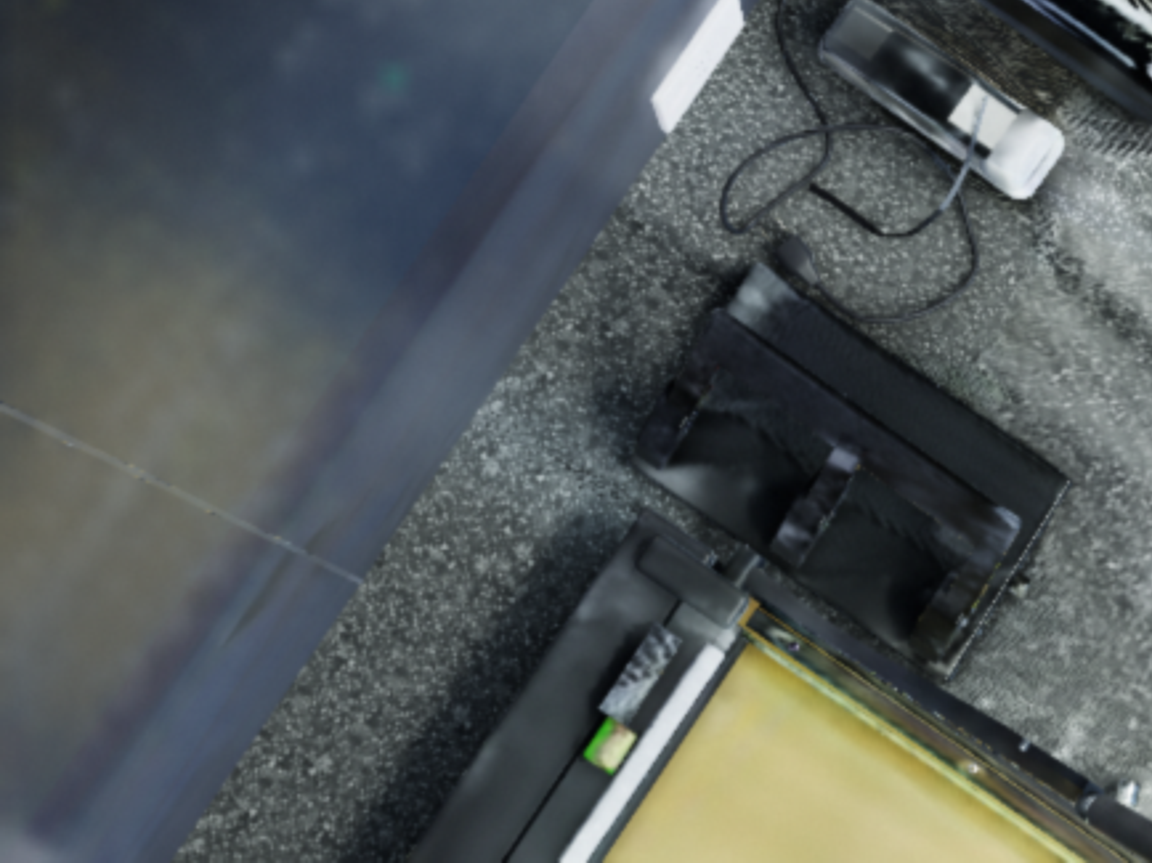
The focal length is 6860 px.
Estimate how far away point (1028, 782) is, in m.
4.29
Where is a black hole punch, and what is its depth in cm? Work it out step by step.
Location: (850, 500)
Opposite edges: (687, 358), (1024, 593)
Size in pixels = sqrt((1024 - 687)^2 + (593 - 358)^2) = 411 px
Actual size ≈ 26.6 cm
Depth = focal length * actual size / size in pixels = 6860 * 26.6 / 411 = 444.0 cm
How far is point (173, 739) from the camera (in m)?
3.96
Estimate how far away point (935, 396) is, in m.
4.34
